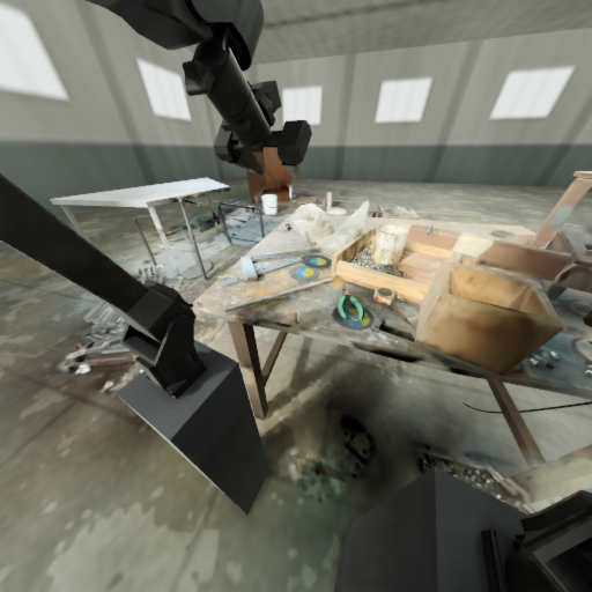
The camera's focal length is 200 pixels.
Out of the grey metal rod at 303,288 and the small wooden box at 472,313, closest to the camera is the small wooden box.
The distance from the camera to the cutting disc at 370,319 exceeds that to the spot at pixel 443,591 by 27.8 cm.
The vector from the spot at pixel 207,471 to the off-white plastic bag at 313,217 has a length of 76.1 cm.
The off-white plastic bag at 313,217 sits 73.5 cm from the camera.
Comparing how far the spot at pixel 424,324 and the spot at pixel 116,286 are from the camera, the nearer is the spot at pixel 116,286.
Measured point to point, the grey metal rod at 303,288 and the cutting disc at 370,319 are 19.2 cm apart.
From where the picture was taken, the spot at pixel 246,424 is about 48.0 cm away.
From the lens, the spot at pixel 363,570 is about 38.4 cm away.
